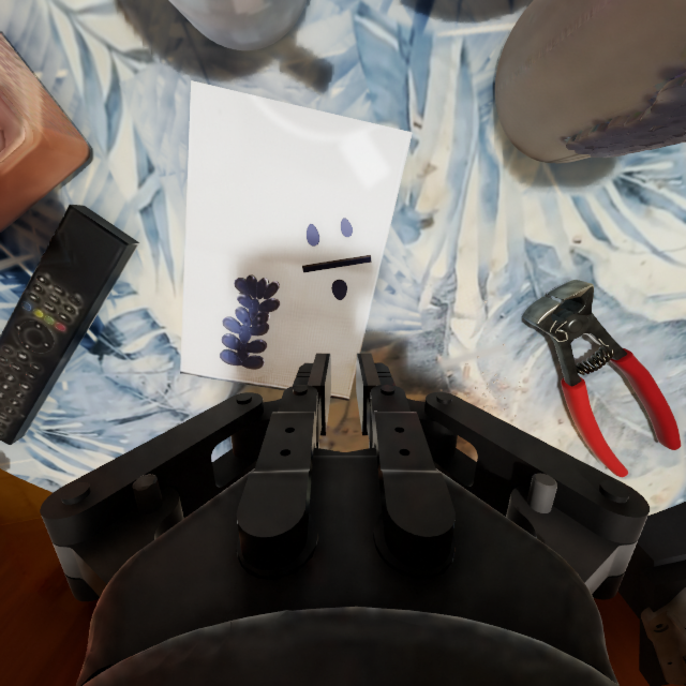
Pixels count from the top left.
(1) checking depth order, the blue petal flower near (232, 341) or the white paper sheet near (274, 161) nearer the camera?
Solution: the white paper sheet
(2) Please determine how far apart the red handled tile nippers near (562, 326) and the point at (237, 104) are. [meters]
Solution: about 0.279 metres
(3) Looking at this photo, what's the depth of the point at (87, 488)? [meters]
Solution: about 0.070 metres
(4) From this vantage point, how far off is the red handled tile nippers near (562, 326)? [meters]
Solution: about 0.249 metres
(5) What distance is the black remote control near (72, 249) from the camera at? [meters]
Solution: about 0.229 metres
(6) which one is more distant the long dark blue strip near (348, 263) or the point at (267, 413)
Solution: the long dark blue strip near (348, 263)
